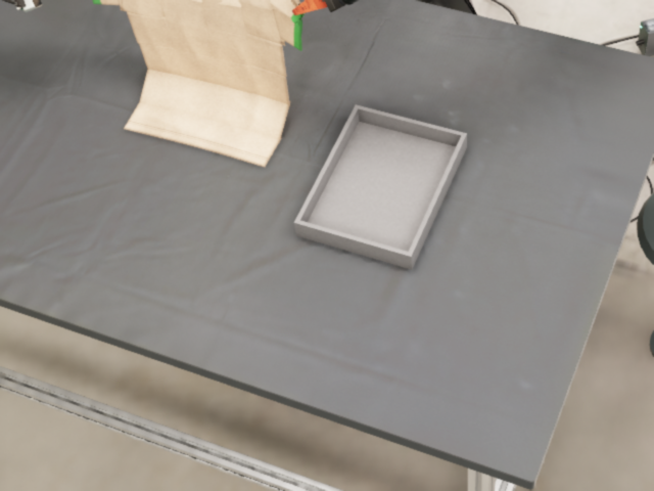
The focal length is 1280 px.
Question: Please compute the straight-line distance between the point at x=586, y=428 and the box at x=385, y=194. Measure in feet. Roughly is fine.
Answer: Straight line: 3 ft.

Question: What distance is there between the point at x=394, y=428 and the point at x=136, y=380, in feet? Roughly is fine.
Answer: Approximately 4 ft.

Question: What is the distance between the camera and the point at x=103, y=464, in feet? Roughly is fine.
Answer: It's roughly 10 ft from the lens.

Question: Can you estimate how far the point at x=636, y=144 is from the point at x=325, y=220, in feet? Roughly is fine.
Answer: My estimate is 2 ft.

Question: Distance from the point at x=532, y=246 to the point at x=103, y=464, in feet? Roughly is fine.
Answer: Somewhere around 4 ft.

